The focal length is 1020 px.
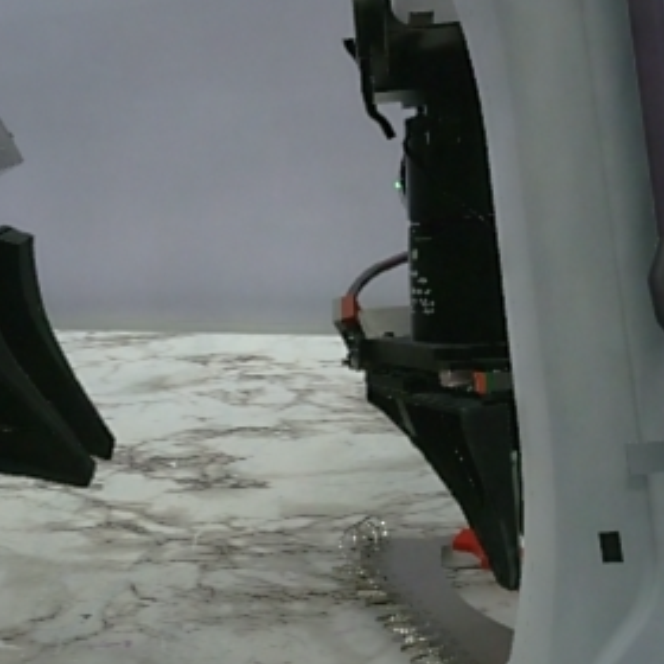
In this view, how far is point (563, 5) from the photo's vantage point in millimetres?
184

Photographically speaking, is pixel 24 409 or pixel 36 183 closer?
pixel 24 409

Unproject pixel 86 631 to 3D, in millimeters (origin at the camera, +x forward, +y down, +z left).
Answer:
(549, 160, 131)

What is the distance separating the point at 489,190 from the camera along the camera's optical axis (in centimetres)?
44.7

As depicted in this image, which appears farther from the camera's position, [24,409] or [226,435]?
[226,435]

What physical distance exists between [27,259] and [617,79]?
0.384 meters

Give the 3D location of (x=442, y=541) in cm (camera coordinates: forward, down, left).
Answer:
(59.6, 12.0, -6.3)

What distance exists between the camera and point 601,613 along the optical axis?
17.4 cm

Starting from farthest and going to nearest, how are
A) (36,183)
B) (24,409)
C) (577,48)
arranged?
(36,183) > (24,409) > (577,48)

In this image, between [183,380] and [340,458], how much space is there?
0.810ft

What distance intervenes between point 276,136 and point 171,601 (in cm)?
56.7

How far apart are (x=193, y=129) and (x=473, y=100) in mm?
641

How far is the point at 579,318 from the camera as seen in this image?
0.586ft

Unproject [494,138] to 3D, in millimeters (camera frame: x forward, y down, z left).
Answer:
(209, -40, -34)

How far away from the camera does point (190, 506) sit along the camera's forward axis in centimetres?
68.1

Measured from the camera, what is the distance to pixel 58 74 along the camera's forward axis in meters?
1.090

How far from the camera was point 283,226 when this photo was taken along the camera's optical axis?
104.6cm

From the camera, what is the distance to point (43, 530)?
0.668 m

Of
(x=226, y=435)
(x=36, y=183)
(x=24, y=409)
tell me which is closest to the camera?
(x=24, y=409)

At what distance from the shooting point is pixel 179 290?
1116mm

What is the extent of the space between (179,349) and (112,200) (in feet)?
0.679

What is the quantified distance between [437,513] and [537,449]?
0.454m
